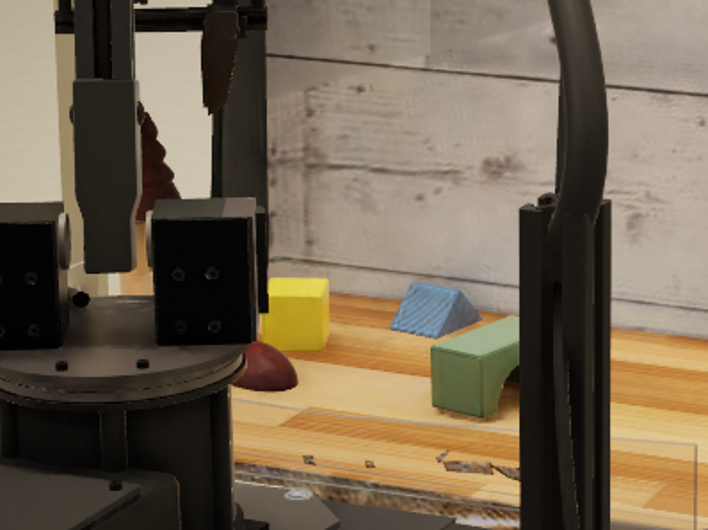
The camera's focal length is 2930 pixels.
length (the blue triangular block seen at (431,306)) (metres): 0.04
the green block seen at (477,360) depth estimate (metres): 1.30
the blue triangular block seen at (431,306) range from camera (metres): 1.44
